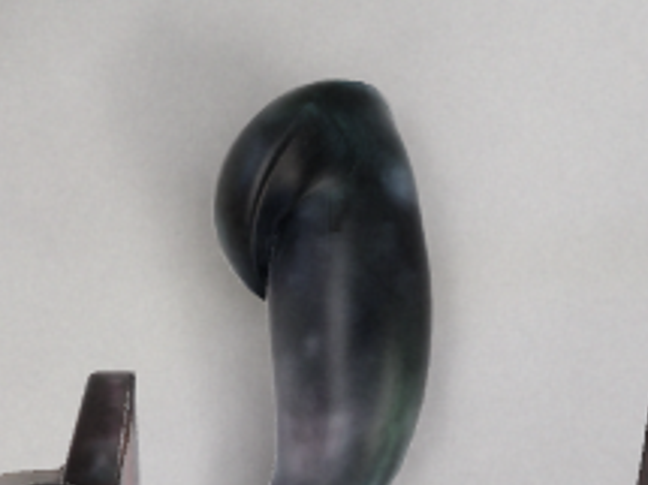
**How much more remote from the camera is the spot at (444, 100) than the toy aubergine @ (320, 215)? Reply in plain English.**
Compared with the toy aubergine @ (320, 215), the spot at (444, 100) is farther from the lens by 6.6 centimetres.

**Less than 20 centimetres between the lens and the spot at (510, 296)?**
No.

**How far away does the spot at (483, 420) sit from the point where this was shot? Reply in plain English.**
The distance between the camera and the spot at (483, 420) comes out to 29.6 centimetres.

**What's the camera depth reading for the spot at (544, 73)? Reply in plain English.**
The photo places the spot at (544, 73) at a depth of 33.3 centimetres.

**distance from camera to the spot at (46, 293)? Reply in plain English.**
Along the camera's viewing axis, the spot at (46, 293) is 26.5 centimetres out.

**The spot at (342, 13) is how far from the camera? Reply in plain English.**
The depth of the spot at (342, 13) is 31.5 centimetres.

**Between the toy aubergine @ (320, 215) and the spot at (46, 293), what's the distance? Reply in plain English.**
The straight-line distance between the toy aubergine @ (320, 215) and the spot at (46, 293) is 7.3 centimetres.

